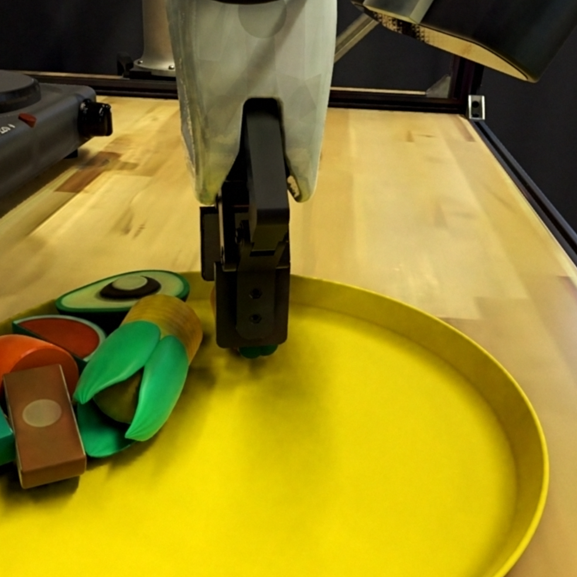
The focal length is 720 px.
Q: For the point at x=2, y=183 and the brown toy food block at x=61, y=457, how much farther from the camera is the first?
A: 25.4 centimetres
Q: Estimate how far from the lens the point at x=88, y=137 is.
A: 64.3 centimetres
Q: What's the camera depth reading for the point at x=444, y=542?
A: 25.0 centimetres
Q: Length of the straight line joining the point at x=88, y=137 and the point at x=2, y=183?
A: 15.2 centimetres
Q: Quick one: the point at x=337, y=477 nearer the lens than the point at x=536, y=61? Answer yes or no.
A: no
Q: Please determine how far apart the brown toy food block at x=61, y=457 and the point at x=441, y=289 are.
A: 26.9 centimetres
Q: Measure the point at x=337, y=477 to the point at x=536, y=61, straight line.
A: 16.6 centimetres
Q: How much deeper does the point at x=441, y=289 sit in the image than the point at x=523, y=575?
A: 20.3 centimetres
